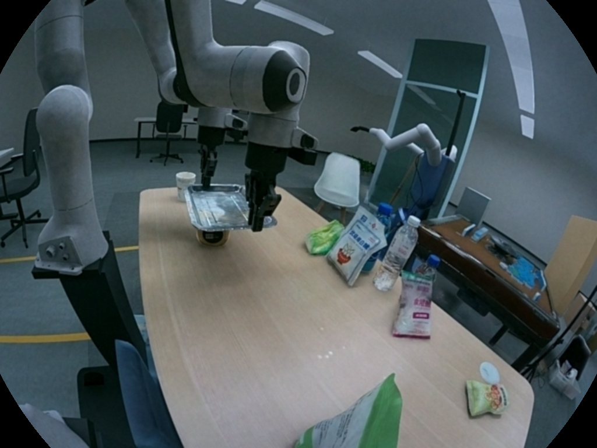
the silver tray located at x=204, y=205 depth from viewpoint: 525 mm
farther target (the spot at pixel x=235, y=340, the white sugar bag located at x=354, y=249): The white sugar bag located at x=354, y=249
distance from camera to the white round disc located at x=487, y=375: 337 mm
